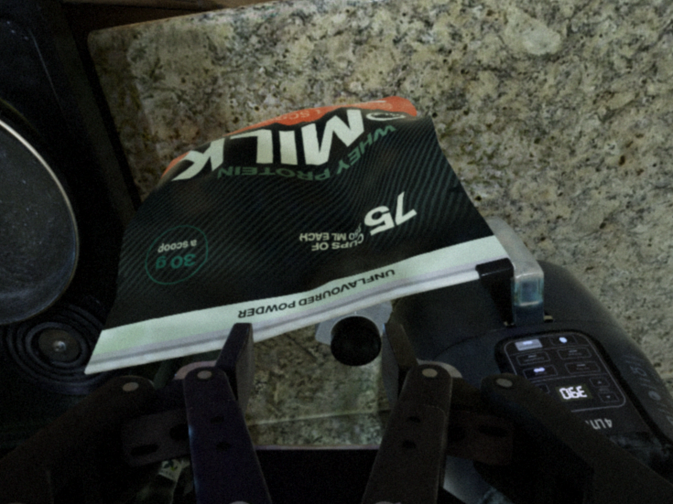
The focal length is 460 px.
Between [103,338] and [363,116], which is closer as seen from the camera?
[103,338]

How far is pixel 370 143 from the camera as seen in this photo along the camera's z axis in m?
0.38

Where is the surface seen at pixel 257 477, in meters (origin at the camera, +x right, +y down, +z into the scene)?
(-0.014, 0.040, 0.081)

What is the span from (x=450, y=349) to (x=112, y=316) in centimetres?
33.0

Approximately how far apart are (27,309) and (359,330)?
39.7 centimetres

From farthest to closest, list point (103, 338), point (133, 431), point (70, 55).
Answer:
point (70, 55) → point (103, 338) → point (133, 431)

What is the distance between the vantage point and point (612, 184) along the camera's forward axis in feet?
1.97

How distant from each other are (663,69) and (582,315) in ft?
0.98

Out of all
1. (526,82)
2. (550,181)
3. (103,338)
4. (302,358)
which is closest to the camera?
(103,338)

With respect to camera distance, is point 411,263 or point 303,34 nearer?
point 411,263

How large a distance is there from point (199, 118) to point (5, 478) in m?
0.50

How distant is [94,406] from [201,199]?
28.6 centimetres

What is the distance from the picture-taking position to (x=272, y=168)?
399 mm

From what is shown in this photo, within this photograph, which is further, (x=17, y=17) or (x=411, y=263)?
(x=17, y=17)

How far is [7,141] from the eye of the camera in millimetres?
475

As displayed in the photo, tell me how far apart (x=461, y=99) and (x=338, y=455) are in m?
0.52

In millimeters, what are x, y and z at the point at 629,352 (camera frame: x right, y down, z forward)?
(280, 97, 451)

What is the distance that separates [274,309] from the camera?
0.30 meters

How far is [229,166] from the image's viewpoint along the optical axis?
395mm

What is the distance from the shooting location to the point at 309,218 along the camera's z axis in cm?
36.2

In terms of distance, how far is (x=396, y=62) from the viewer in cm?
52.0

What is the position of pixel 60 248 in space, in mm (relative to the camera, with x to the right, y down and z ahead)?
(-328, -4, 532)

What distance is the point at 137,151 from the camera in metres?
0.55
